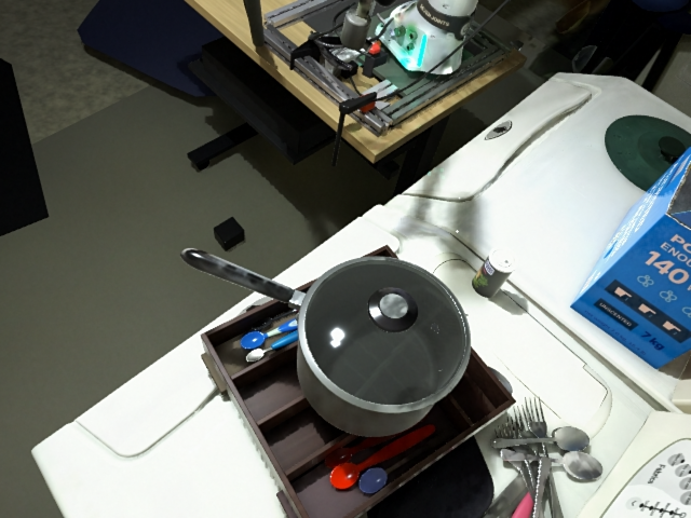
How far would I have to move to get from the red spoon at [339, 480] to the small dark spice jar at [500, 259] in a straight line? ~37.6 centimetres
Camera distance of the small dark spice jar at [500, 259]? ~76.9 centimetres
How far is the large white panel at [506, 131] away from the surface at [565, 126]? ~11.9 centimetres
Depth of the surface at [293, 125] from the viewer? ~152.4 centimetres
